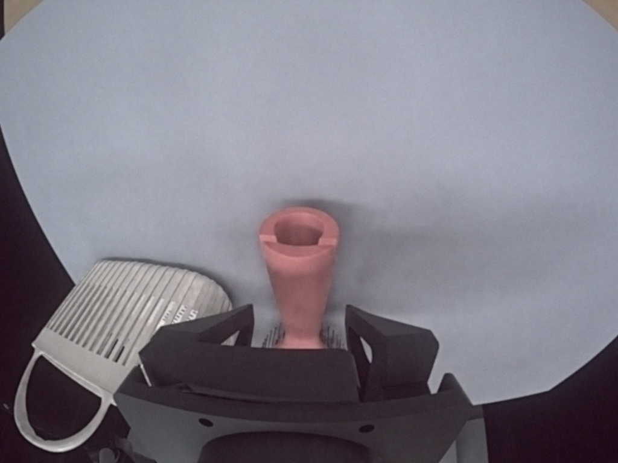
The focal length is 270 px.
Could you estimate how far the spot at [217, 144] is from the camera (millimetres)?
Answer: 118 mm.
Of the spot at [184, 155] and the pink hairbrush at pixel [295, 255], which sits deeper in the scene?
Answer: The spot at [184, 155].
How far back from the lens is the spot at [293, 38] (millimetres)?
Answer: 85 mm.
how far away is the white slotted basket at pixel [158, 289] from the camera in this shot
Answer in millimetres.
Answer: 153 mm.
